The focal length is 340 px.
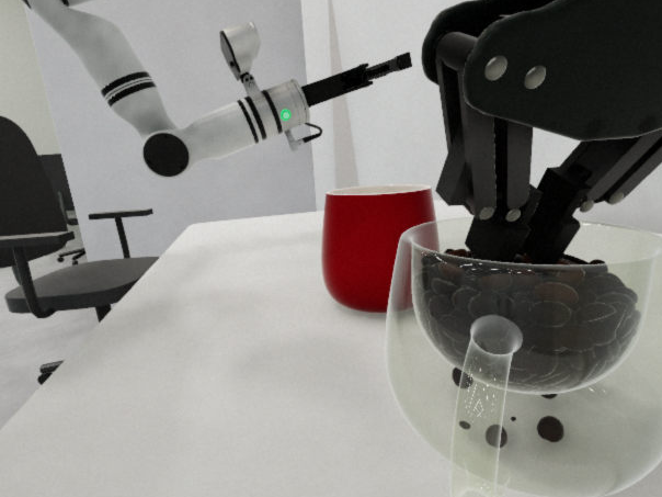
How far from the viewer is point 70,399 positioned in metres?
0.169

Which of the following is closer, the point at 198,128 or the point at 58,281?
the point at 198,128

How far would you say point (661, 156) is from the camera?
0.341 ft

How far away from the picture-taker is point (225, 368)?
18.9 centimetres

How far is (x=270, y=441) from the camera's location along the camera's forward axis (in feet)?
0.446

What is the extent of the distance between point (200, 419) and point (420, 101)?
3.135 ft

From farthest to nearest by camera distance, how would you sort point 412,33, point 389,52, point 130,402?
point 389,52
point 412,33
point 130,402

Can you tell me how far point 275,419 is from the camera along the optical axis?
0.148 metres

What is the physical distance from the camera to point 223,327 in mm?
238

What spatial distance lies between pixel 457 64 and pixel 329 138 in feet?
6.160

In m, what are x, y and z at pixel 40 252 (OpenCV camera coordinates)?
(-1.158, 0.018, 1.321)

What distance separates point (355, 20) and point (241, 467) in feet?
4.964

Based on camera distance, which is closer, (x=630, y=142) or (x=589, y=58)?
(x=589, y=58)

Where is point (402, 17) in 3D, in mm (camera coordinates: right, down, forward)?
(202, -650, 958)

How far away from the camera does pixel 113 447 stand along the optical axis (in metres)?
0.137

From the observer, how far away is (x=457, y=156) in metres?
0.096

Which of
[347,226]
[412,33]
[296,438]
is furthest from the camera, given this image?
[412,33]

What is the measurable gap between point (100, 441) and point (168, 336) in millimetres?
93

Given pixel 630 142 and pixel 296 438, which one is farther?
pixel 296 438

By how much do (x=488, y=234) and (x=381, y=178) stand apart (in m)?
1.152

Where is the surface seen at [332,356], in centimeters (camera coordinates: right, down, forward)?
(0.1, 6.2, 19.4)

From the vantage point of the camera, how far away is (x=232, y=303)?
0.919 feet

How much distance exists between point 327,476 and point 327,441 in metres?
0.016
